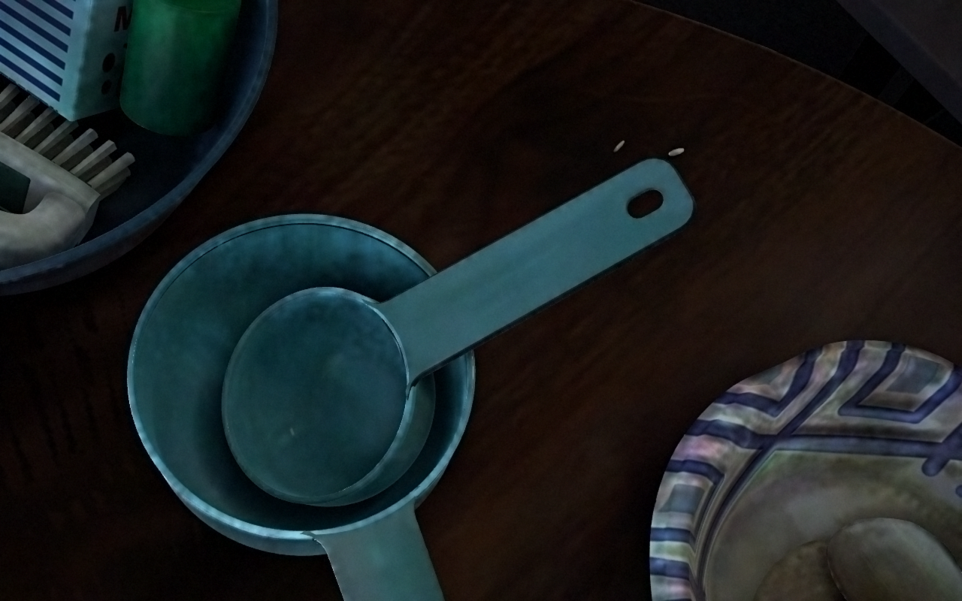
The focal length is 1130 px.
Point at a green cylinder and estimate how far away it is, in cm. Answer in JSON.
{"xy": [179, 56], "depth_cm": 32.8}
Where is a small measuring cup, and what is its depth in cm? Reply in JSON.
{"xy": [298, 402], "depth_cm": 34.3}
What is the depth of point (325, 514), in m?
0.329
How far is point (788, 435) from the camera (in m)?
0.344
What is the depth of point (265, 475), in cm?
31.9
